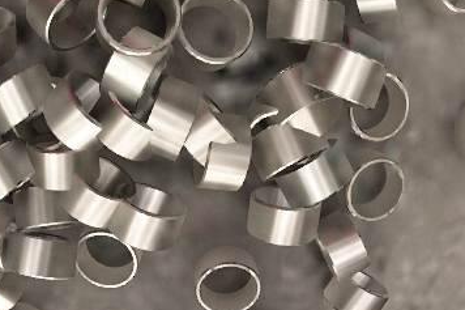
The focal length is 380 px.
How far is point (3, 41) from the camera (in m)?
0.079
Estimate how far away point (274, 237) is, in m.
0.083
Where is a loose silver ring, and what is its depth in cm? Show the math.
Location: (166, 0)
Edges: (95, 15), (181, 15)
Apparent span = 181 − 95 = 86 px
Physical span ≈ 1.7 cm
Distance = focal length × physical span / apparent span = 380 × 1.7 / 86 = 7.5 cm
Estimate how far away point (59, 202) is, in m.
0.083
